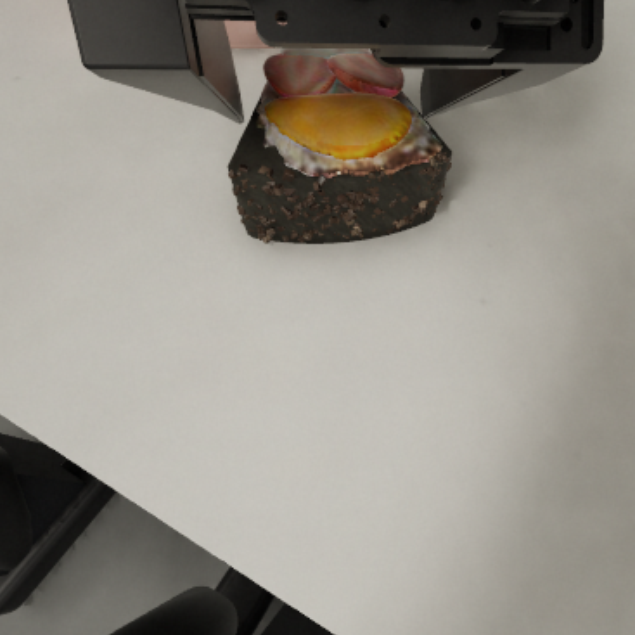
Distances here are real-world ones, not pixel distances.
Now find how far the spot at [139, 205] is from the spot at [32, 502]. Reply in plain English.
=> Close to 681 mm.
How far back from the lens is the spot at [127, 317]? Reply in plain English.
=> Around 180 mm.
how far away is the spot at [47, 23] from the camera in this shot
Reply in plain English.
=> Maybe 246 mm.
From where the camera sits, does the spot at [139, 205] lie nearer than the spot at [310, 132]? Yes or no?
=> no
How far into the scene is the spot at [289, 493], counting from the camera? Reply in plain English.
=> It's roughly 150 mm from the lens.
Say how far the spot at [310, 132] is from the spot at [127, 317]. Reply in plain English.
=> Estimated: 91 mm.
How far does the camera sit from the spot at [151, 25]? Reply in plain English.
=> About 106 mm.
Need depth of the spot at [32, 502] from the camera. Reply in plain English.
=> The spot at [32, 502] sits about 742 mm away.
